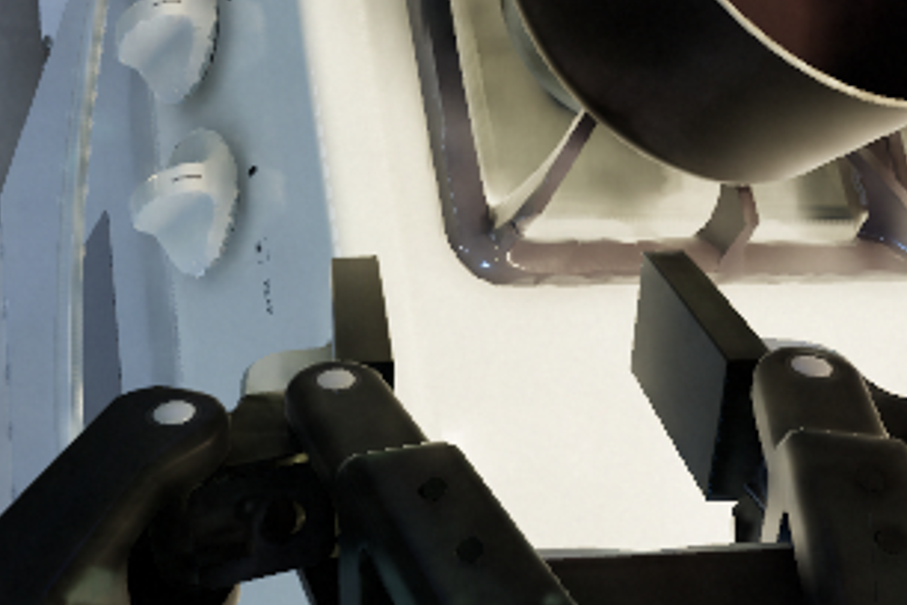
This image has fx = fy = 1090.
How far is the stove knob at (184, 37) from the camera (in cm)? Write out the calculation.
Physical span ≈ 3.5 cm
Edges: (144, 0), (210, 61)
Span in pixels = √((210 - 144)² + (61 - 0)²) = 90 px
Depth = focal length · physical span / span in pixels = 1090 · 3.5 / 90 = 42.4 cm
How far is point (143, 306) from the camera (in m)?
0.533
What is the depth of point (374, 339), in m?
0.140
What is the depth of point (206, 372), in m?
0.426
